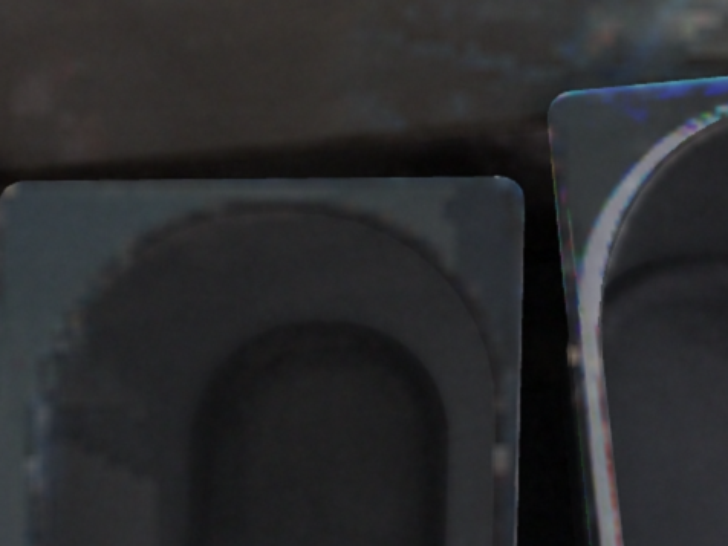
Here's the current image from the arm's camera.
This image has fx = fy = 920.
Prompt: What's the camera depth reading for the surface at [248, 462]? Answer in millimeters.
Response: 266 mm

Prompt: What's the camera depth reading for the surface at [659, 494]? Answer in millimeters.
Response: 252 mm

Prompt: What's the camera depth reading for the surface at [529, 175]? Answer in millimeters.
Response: 222 mm

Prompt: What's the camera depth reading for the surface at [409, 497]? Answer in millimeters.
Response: 261 mm

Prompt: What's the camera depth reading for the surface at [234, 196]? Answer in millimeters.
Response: 178 mm

